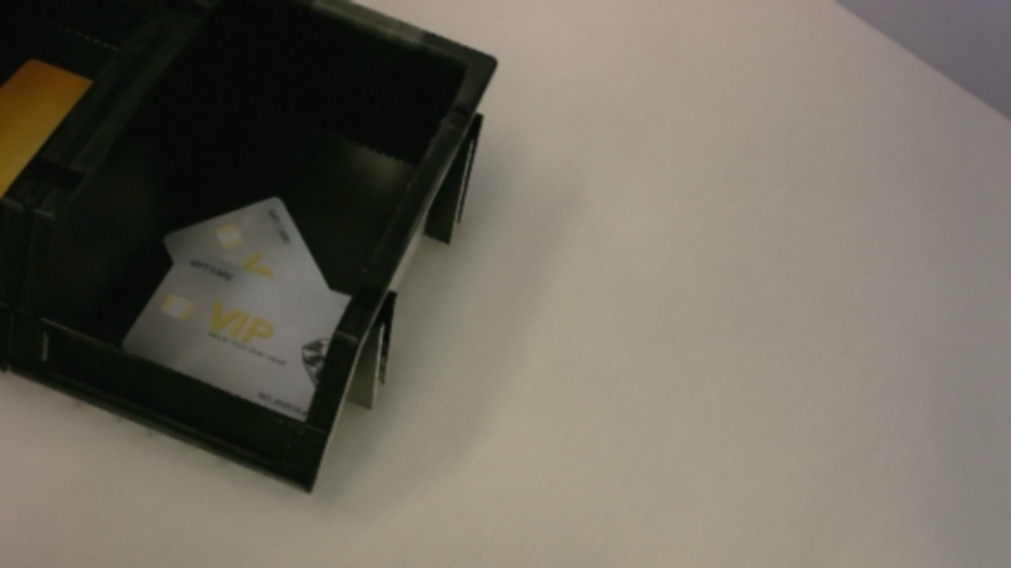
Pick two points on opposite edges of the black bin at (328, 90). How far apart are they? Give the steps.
Physical size ≈ 12.3 cm
Opposite edges: (80, 145), (402, 276)
Size in the image = √((402 − 80)² + (276 − 145)²) = 348 px
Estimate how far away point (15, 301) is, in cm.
32.5
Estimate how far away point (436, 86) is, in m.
0.390
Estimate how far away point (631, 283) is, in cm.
43.3
